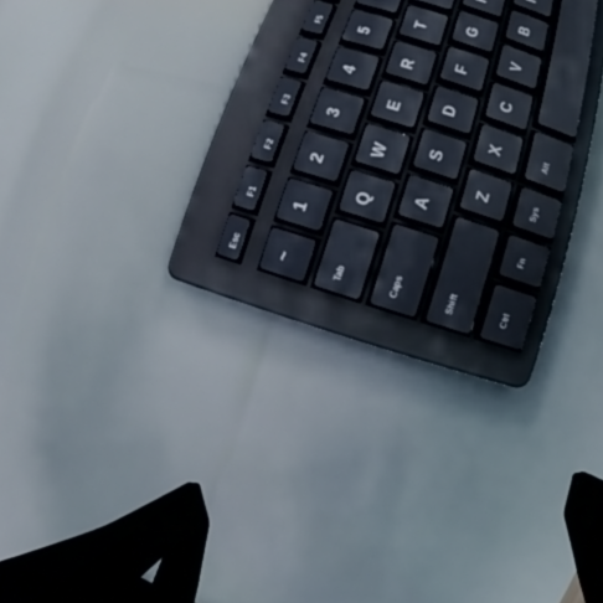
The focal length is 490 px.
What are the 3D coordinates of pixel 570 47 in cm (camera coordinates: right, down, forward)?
(10.3, -9.9, 15.3)

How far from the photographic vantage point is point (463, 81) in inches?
6.24

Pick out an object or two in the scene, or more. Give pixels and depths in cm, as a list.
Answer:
- black keyboard (362, 133): 16.4 cm

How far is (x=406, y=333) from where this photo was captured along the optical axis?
164 mm

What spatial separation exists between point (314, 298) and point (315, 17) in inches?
4.19

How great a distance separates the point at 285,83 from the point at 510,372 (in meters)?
0.131

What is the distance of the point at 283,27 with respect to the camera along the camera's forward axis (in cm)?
17.0

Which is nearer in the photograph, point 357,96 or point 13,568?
point 13,568

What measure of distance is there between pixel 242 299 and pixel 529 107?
12.5 centimetres

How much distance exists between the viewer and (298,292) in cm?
16.8

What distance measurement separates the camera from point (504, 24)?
15.9 cm

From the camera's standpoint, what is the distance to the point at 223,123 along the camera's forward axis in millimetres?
172

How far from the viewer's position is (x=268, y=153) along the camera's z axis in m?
0.167

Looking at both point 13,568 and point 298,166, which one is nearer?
point 13,568

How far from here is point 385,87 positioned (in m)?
0.162

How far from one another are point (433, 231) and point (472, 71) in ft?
0.206

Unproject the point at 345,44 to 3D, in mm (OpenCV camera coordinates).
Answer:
(15, -96, 166)
